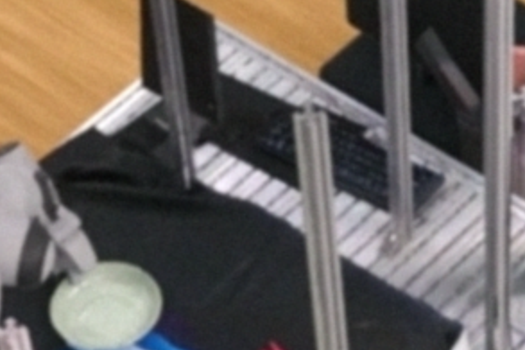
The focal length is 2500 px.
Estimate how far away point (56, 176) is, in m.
4.73
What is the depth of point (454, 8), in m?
4.95
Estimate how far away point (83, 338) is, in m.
4.47
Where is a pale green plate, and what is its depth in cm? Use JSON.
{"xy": [120, 295], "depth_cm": 452.6}
